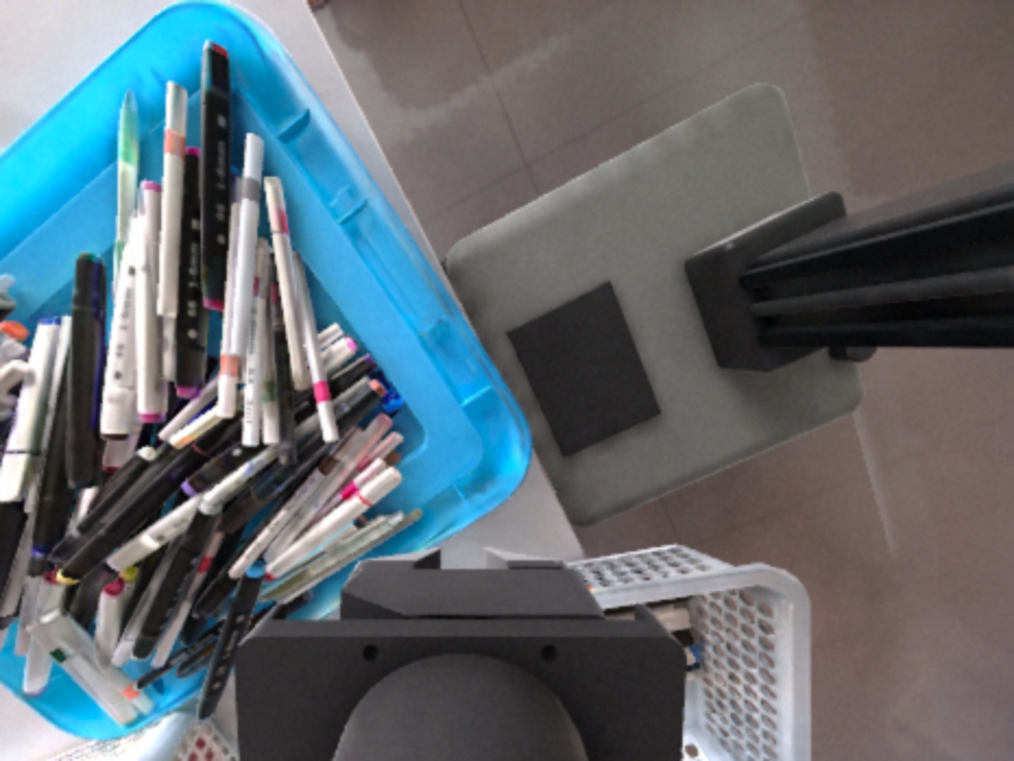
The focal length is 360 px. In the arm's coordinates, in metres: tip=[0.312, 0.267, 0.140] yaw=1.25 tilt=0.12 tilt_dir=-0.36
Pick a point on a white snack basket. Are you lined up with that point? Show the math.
White snack basket: pixel (153, 746)
Where the gripper would land: (463, 482)
Gap right in the image ≈ -0.242 m
Gap up in the image ≈ -0.198 m
Image right, in the arm's axes = (cos(yaw), sin(yaw)) = (cos(1.25), sin(1.25)) = (0.315, 0.949)
Image up, in the arm's axes = (-sin(yaw), cos(yaw)) = (-0.949, 0.315)
Move = gap right × image right + gap up × image up = -0.242 × (0.315, 0.949) + (-0.198) × (-0.949, 0.315) = (0.112, -0.292) m
Target = tip + move = (0.312, 0.267) + (0.112, -0.292) = (0.424, -0.025) m
Distance to move = √(0.112² + (-0.292)²) = 0.313 m
Lined up (within 0.02 m)? 0.313 ≥ 0.02, so no
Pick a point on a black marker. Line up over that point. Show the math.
Black marker: pixel (214, 138)
Where the gripper would land: (463, 482)
Gap right in the image ≈ -0.149 m
Gap up in the image ≈ 0.231 m
Image right, in the arm's axes = (cos(yaw), sin(yaw)) = (cos(1.25), sin(1.25)) = (0.315, 0.949)
Image up, in the arm's axes = (-sin(yaw), cos(yaw)) = (-0.949, 0.315)
Move = gap right × image right + gap up × image up = -0.149 × (0.315, 0.949) + 0.231 × (-0.949, 0.315) = (-0.266, -0.069) m
Target = tip + move = (0.312, 0.267) + (-0.266, -0.069) = (0.046, 0.198) m
Distance to move = √((-0.266)² + (-0.069)²) = 0.275 m
Lined up to begin with (within 0.02 m)? 0.275 ≥ 0.02, so no
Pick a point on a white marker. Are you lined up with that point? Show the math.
White marker: pixel (284, 249)
Where the gripper would land: (463, 482)
Gap right in the image ≈ -0.115 m
Gap up in the image ≈ 0.169 m
Image right, in the arm's axes = (cos(yaw), sin(yaw)) = (cos(1.25), sin(1.25)) = (0.315, 0.949)
Image up, in the arm's axes = (-sin(yaw), cos(yaw)) = (-0.949, 0.315)
Move = gap right × image right + gap up × image up = -0.115 × (0.315, 0.949) + 0.169 × (-0.949, 0.315) = (-0.197, -0.056) m
Target = tip + move = (0.312, 0.267) + (-0.197, -0.056) = (0.115, 0.211) m
Distance to move = √((-0.197)² + (-0.056)²) = 0.205 m
Lined up (within 0.02 m)? 0.205 ≥ 0.02, so no
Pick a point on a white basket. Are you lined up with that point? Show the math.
White basket: pixel (794, 642)
Where the gripper would land: (463, 482)
Gap right in the image ≈ 0.211 m
Gap up in the image ≈ -0.075 m
Image right, in the arm's axes = (cos(yaw), sin(yaw)) = (cos(1.25), sin(1.25)) = (0.315, 0.949)
Image up, in the arm's axes = (-sin(yaw), cos(yaw)) = (-0.949, 0.315)
Move = gap right × image right + gap up × image up = 0.211 × (0.315, 0.949) + (-0.075) × (-0.949, 0.315) = (0.138, 0.177) m
Target = tip + move = (0.312, 0.267) + (0.138, 0.177) = (0.450, 0.444) m
Distance to move = √(0.138² + 0.177²) = 0.224 m
Lined up (within 0.02 m)? 0.224 ≥ 0.02, so no
